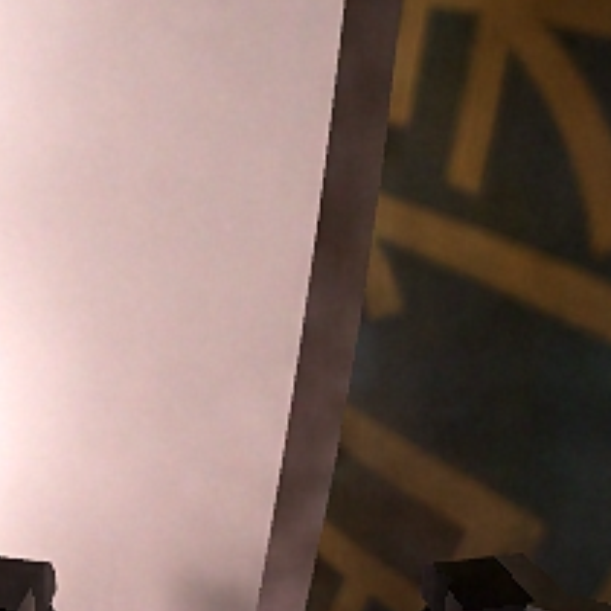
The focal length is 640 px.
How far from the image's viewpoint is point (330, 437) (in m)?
0.07

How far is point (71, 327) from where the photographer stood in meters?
0.09

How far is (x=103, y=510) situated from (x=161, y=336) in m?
0.03

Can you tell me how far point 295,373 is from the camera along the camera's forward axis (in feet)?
0.20

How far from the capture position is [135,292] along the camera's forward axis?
3.12 inches

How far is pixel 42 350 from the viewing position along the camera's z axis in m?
0.10

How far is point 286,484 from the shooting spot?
0.07 m

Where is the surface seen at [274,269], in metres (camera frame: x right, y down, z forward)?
(-0.003, -0.004, 0.063)

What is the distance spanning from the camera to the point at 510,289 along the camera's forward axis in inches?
4.68

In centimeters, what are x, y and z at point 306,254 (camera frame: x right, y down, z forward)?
(0.0, -0.5, 6.1)

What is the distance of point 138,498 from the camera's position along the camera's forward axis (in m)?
0.08

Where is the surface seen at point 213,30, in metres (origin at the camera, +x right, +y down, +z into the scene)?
(-0.010, -0.031, 0.068)

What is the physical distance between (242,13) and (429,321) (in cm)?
8.3

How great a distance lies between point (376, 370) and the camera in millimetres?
141
